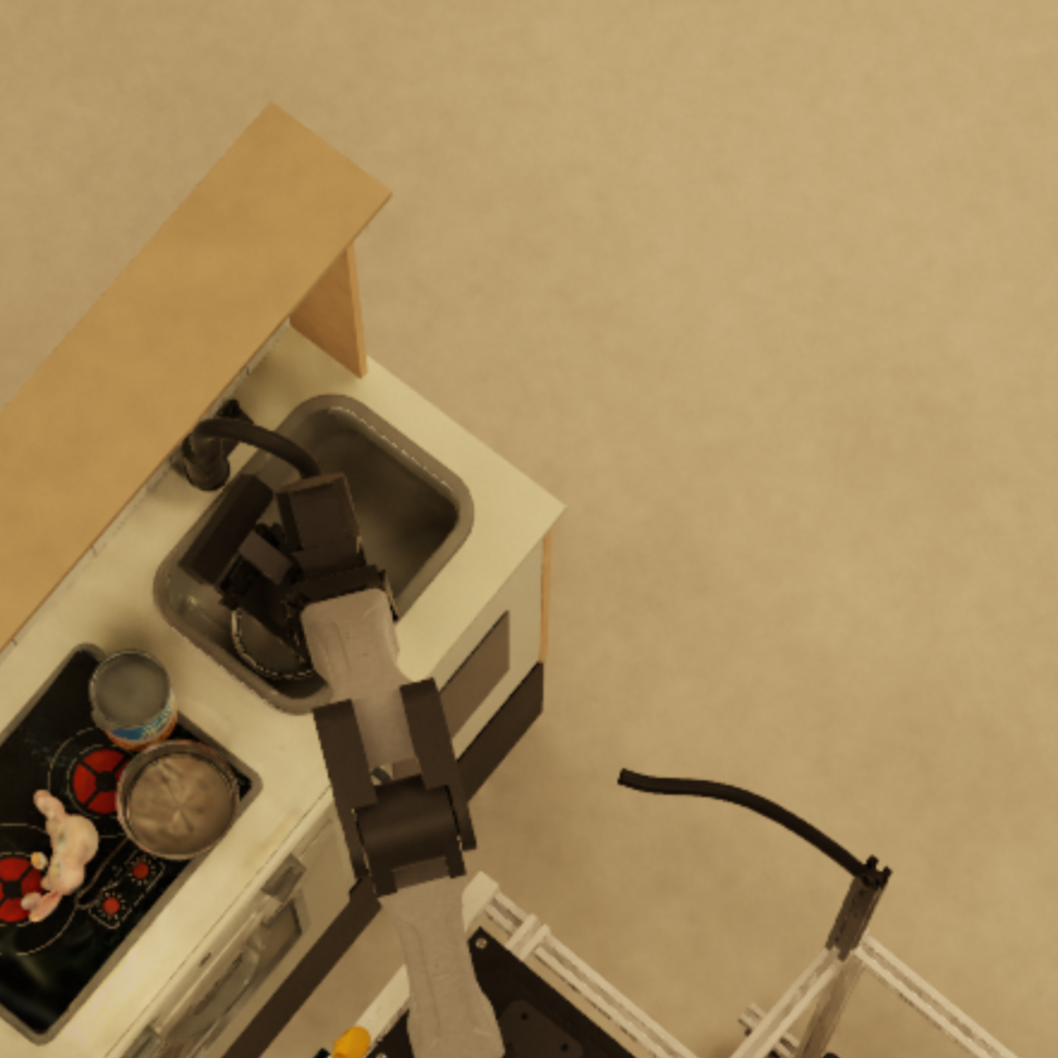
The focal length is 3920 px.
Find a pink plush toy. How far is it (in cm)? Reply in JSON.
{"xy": [70, 831], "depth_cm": 310.3}
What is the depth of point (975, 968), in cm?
379.6
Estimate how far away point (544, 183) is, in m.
4.001
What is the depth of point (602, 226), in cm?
398.9
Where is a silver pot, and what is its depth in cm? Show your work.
Pixel: (192, 807)
Opposite edges: (122, 771), (163, 859)
Apparent span = √((163 - 122)² + (859 - 771)²) = 97 px
Physical span ≈ 7.9 cm
Distance = focal length × physical span / apparent span = 3920 × 7.9 / 97 = 319.3 cm
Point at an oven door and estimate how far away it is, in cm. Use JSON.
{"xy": [317, 896], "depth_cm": 341.6}
